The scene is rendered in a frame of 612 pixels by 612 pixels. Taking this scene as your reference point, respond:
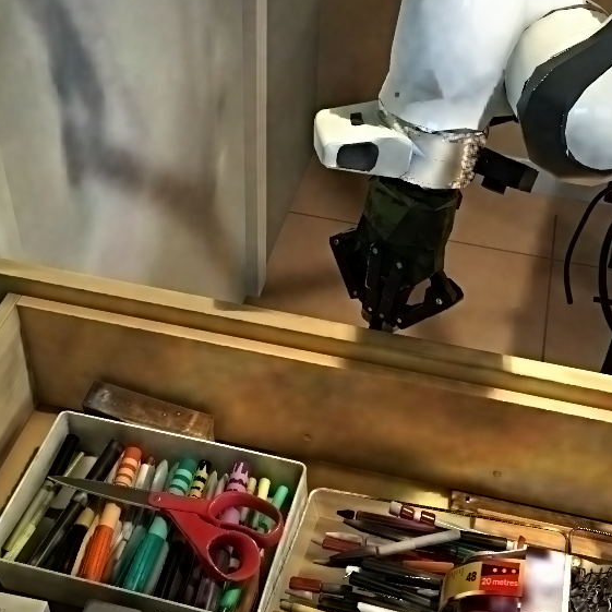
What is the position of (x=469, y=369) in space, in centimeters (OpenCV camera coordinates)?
(13.7, 5.3, 81.3)

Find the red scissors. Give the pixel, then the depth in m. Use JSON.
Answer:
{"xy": [196, 514], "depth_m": 0.817}

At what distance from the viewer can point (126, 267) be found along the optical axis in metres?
1.348

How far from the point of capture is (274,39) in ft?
6.078

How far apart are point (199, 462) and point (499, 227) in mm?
1564

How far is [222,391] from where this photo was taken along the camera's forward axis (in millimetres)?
892

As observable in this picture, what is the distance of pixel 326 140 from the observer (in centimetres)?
72.2

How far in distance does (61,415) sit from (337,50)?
5.224 feet

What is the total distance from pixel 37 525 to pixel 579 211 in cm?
180.0

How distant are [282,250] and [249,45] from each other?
0.634 metres

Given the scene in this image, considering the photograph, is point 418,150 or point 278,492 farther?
point 278,492

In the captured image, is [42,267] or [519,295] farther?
[519,295]

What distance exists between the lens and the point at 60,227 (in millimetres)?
1111

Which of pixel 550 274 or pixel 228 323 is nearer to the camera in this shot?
pixel 228 323

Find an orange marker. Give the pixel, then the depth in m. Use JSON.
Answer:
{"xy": [112, 512], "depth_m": 0.832}

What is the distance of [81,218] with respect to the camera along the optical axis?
1.163m

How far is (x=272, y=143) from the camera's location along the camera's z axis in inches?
79.20

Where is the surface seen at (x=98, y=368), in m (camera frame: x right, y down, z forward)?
(-0.191, 0.057, 0.912)

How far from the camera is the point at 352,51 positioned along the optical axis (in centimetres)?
228.3
